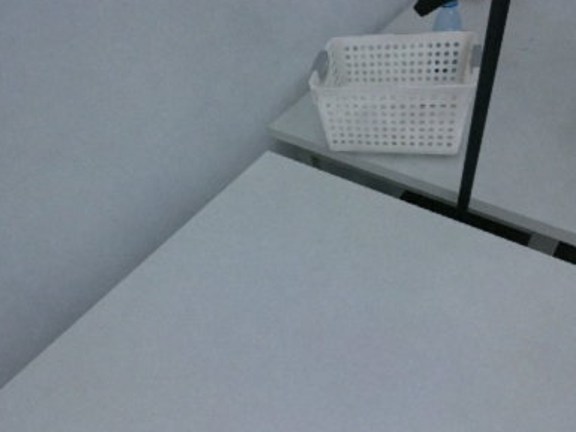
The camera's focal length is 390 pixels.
What's the distance to the point at (74, 429) from the camera position in inches? Roughly is fine. Answer in a sentence. Answer: Its depth is about 19 inches.
Estimate the distance between the camera and the white basket located at (397, 126). (Unit: inches) Roughly is fine. Tell me briefly. Answer: About 25 inches from the camera.
Please tell me the depth of the point at (521, 281) as seen from the camera. (Unit: inches) Roughly is fine. Answer in a sentence. Answer: It's about 18 inches away.
What depth would a depth sensor at the camera report for the point at (273, 85) in inches? Roughly is fine. Tell me briefly. Answer: 31 inches.
how far between the white basket located at (397, 126) and the point at (376, 198)
(Unit: inches) Roughly is fine. Answer in a sentence. Answer: My estimate is 5 inches.
From this vantage point, how far off is the point at (519, 377) in inches? Roughly is fine. Answer in a sentence. Answer: It's 16 inches away.
